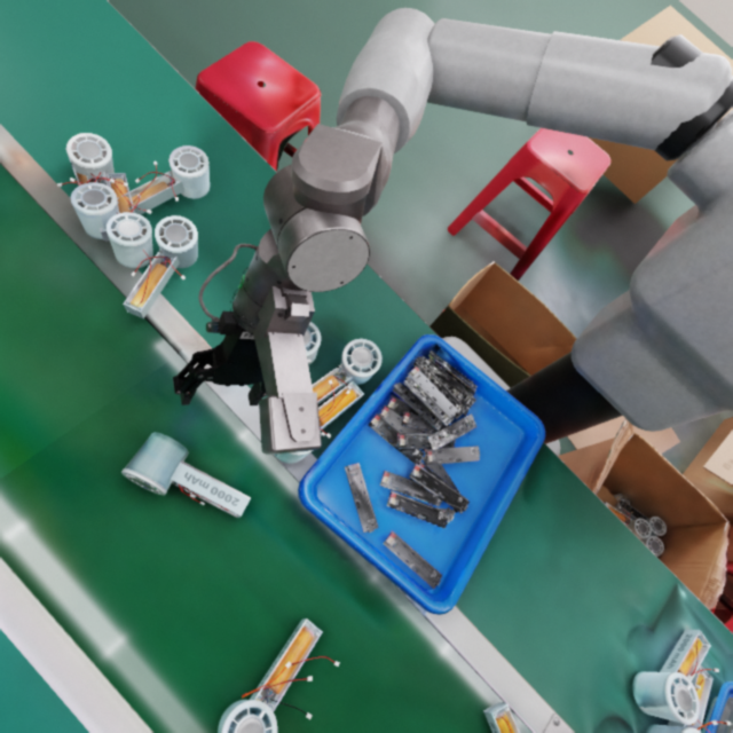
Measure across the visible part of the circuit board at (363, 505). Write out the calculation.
True size ≈ 9.4 cm
Edges: (351, 465), (371, 532)
Apparent size = √((371 - 351)² + (532 - 465)²) = 70 px
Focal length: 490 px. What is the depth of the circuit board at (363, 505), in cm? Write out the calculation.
Distance = focal length × true size / apparent size = 490 × 9.4 / 70 = 65.8 cm
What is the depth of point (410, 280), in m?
1.803
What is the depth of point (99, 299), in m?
0.695
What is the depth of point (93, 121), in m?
0.796
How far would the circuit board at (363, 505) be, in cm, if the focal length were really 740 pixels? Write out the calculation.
Distance = focal length × true size / apparent size = 740 × 9.4 / 70 = 99.4 cm
